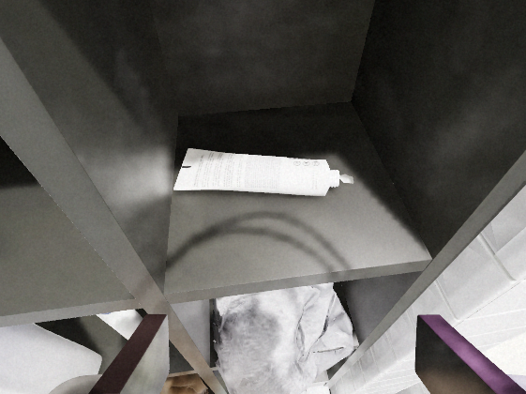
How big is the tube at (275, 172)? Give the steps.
Physical span ~ 13.5 cm
Edges: (181, 169), (339, 175)
Span in pixels = sqrt((339 - 181)**2 + (175 - 169)**2) = 158 px
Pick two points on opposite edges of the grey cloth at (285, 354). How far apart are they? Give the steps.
Physical span ~ 17.7 cm
Edges: (215, 364), (353, 346)
Span in pixels = sqrt((353 - 215)**2 + (364 - 346)**2) = 139 px
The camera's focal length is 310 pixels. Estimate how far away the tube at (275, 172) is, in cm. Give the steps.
Distance from the camera = focal length * physical span / span in pixels = 310 * 13.5 / 158 = 26.5 cm
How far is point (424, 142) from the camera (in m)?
0.226
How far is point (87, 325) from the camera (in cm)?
42.9
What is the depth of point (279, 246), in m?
0.237
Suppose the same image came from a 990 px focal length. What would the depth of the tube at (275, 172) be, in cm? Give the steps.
Distance from the camera = focal length * physical span / span in pixels = 990 * 13.5 / 158 = 84.6 cm
